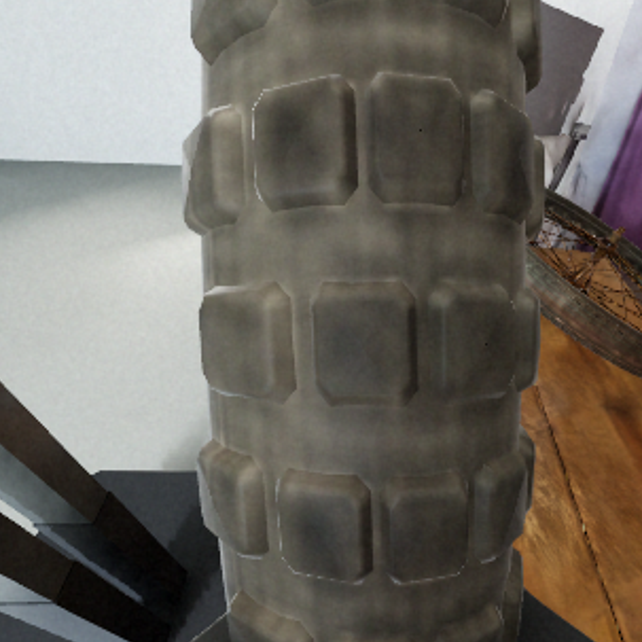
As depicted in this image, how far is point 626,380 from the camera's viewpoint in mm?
524

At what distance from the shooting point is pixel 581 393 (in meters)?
0.517

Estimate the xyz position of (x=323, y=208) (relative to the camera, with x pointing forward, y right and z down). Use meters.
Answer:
(0.046, 0.002, -0.011)

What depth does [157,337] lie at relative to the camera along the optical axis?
1.824 metres

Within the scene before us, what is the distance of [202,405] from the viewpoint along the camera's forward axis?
59.88 inches

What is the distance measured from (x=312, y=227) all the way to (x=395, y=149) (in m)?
0.011

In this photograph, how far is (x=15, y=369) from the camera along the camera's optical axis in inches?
69.22

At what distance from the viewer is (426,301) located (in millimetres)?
43

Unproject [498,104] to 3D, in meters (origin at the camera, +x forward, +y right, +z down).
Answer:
(0.044, 0.020, -0.022)

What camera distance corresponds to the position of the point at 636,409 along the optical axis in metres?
0.484

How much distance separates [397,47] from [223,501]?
5.4 cm

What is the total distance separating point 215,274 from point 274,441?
0.022m

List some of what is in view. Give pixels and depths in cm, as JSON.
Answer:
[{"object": "knobby tire", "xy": [380, 448], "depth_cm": 4.3}]

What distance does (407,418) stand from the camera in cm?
4.3
